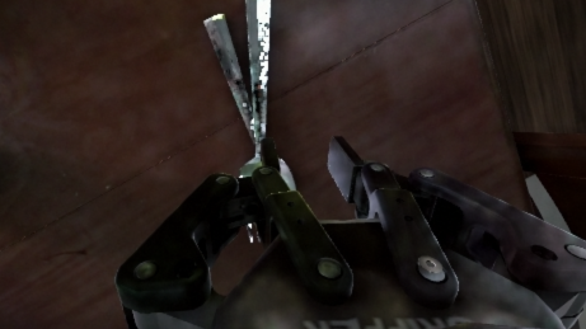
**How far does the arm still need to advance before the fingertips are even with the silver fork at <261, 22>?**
about 64 mm

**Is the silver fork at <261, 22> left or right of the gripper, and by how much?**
19 mm left

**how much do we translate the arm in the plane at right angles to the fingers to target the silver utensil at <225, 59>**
45 mm left; 45 mm up

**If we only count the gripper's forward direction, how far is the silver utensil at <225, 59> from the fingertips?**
about 57 mm

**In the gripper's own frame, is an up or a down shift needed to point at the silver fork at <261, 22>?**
up

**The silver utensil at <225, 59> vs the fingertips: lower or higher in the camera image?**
higher

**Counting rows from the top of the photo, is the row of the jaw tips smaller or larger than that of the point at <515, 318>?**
smaller

